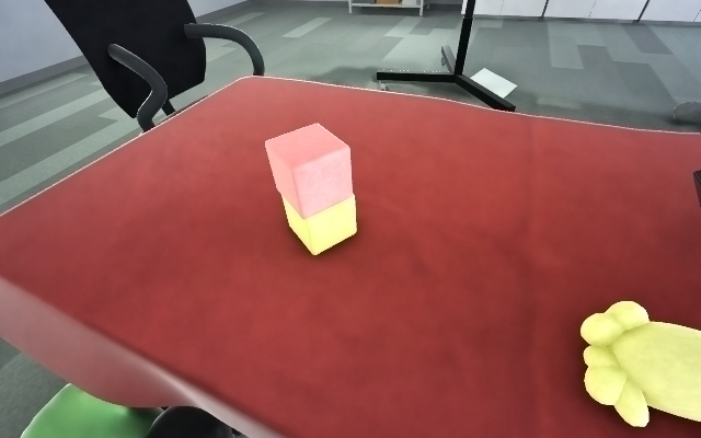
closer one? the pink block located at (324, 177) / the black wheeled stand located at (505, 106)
pink block

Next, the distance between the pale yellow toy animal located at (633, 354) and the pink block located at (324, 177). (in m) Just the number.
0.267

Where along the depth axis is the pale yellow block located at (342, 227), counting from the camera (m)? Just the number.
0.347

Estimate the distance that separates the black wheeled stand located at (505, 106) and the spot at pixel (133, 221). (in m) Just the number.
2.040

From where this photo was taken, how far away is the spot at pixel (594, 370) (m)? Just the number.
0.225

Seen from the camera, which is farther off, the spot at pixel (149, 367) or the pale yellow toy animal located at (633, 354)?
spot at pixel (149, 367)

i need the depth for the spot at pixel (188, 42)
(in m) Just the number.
1.244

